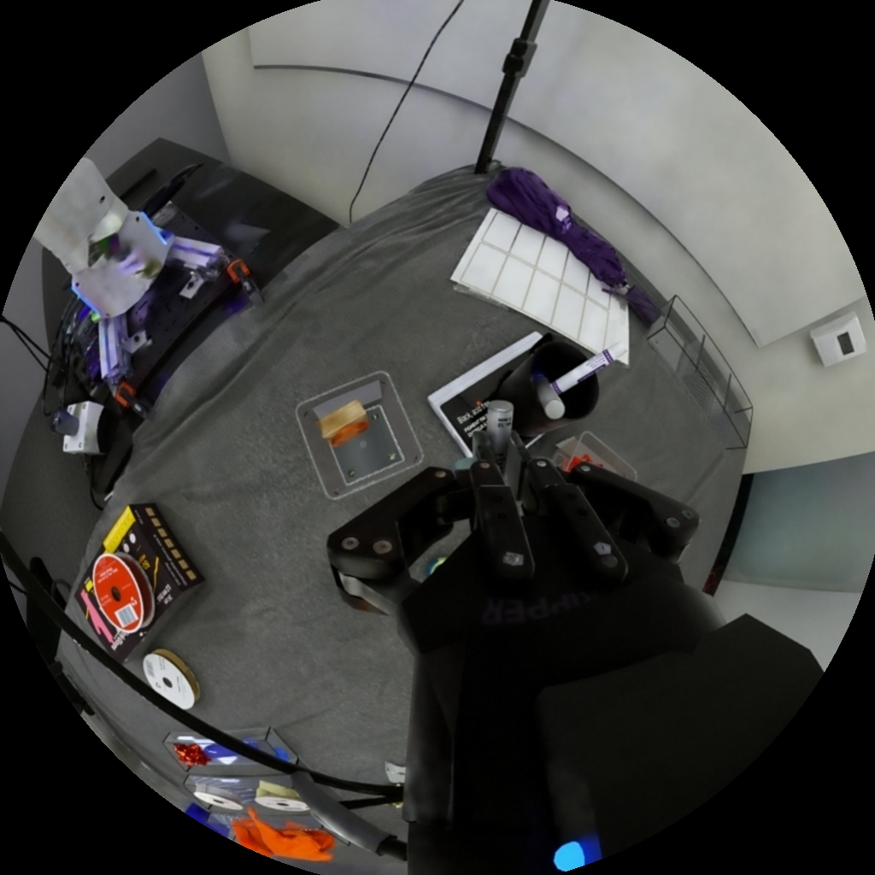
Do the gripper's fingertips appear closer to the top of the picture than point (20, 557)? Yes.
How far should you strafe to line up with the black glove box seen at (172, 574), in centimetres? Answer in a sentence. The TCP must translate sideways to align with the black glove box seen at (172, 574), by 34.2 centimetres left.
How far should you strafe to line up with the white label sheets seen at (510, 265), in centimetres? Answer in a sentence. The TCP must translate sideways to align with the white label sheets seen at (510, 265), by 8.8 centimetres right.
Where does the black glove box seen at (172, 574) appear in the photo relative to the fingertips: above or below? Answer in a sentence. In the photo, the black glove box seen at (172, 574) is below the fingertips.
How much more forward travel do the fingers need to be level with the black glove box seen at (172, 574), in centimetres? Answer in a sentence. Projected onto the approach axis, the distance from the fingertips to the black glove box seen at (172, 574) comes to 0.9 centimetres.
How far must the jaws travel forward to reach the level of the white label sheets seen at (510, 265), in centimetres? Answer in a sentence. In the pointing direction, the distance still to close between the jaws and the white label sheets seen at (510, 265) is 36.0 centimetres.
